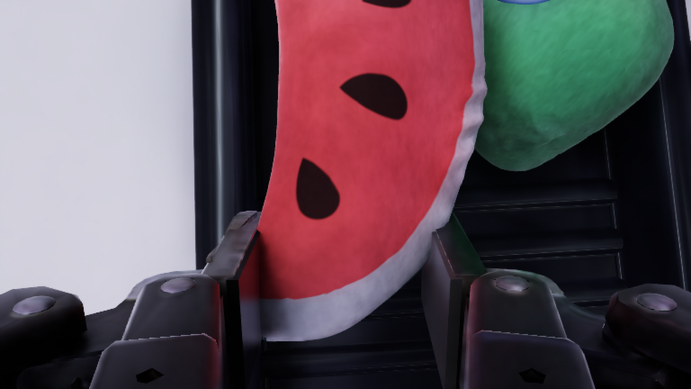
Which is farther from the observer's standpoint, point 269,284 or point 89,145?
point 89,145

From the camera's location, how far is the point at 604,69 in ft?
0.47

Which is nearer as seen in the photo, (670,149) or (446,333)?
(446,333)

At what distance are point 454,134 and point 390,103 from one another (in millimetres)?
15

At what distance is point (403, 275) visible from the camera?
0.373 ft

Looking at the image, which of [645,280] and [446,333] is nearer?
[446,333]

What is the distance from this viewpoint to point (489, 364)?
5.7cm

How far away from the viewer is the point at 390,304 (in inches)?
7.52

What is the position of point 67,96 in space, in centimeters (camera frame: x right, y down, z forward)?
(-9.7, -3.4, 20.1)

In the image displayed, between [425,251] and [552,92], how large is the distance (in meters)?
0.06

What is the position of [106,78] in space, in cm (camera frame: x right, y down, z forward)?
(-8.4, -4.0, 20.3)

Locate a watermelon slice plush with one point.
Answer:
(332,233)

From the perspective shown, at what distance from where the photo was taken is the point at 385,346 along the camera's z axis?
0.625ft

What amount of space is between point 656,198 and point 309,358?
0.12 meters

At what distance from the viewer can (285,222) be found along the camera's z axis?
0.11 metres

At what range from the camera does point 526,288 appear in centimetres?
8.3

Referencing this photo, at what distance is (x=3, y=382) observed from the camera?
3.05 inches
